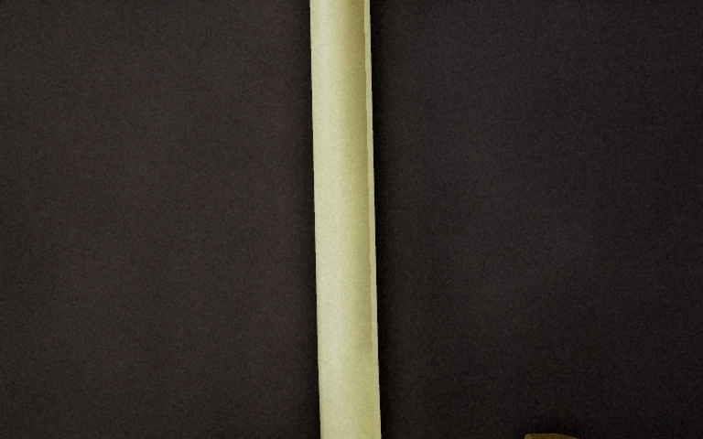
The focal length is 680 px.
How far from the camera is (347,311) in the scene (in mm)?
88

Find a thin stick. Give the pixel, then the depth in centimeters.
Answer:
[342, 211], 8.9 centimeters

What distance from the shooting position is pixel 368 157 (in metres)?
0.091

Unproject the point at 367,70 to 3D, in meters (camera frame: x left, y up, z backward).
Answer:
(-0.002, 0.020, -0.092)

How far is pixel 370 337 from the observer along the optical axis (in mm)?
89

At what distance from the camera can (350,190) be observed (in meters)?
0.089

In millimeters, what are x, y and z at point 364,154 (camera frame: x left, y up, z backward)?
(-2, 9, -90)

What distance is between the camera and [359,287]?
8.9 cm

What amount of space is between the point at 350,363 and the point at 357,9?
0.047m

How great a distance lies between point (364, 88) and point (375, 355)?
3.6 centimetres

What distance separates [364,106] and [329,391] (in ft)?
0.124

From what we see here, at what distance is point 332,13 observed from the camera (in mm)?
90

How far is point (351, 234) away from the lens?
0.089 metres

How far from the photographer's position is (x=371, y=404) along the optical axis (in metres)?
0.089

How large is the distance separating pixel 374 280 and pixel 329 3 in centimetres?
3.7
